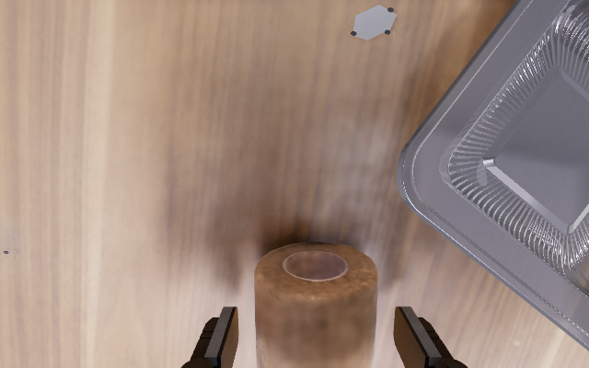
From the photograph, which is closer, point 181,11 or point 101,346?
point 181,11

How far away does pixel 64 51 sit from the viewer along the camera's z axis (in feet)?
0.52

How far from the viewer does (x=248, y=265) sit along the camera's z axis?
0.18 m

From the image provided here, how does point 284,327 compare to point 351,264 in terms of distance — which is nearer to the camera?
point 284,327

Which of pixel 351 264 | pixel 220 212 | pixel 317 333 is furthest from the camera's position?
pixel 220 212

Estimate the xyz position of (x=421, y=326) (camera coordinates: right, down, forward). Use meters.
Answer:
(0.058, 0.065, 0.143)

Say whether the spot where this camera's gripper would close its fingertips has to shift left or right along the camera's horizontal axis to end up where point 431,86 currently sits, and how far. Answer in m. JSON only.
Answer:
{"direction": "right", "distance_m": 0.059}

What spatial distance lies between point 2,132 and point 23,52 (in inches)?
1.73

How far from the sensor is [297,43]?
0.16 meters

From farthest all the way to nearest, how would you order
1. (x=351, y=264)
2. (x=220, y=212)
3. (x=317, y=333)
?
(x=220, y=212), (x=351, y=264), (x=317, y=333)

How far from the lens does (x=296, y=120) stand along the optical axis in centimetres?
16.5

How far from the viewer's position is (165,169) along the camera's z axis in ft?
0.56

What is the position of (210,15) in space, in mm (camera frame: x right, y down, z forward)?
(-41, -83, 155)

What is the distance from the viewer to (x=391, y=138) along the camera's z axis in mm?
167

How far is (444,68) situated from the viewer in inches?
6.28

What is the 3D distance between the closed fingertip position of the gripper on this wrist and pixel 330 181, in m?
0.07

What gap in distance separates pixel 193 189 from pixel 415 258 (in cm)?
13.2

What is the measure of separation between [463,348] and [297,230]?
12.8 cm

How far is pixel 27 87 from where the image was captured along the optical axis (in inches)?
6.37

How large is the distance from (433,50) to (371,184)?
0.244ft

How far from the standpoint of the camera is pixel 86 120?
0.542 ft

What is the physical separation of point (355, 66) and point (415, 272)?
12.0cm

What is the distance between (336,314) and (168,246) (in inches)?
4.18

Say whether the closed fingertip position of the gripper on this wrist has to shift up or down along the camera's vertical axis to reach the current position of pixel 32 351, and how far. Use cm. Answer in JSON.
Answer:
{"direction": "down", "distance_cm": 3.3}

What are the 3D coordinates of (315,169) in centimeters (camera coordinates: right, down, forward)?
(1.1, -0.8, 17.1)

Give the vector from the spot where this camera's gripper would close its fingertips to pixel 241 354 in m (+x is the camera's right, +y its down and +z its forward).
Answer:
(-0.044, 0.035, 0.027)

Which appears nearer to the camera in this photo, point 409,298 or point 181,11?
point 181,11
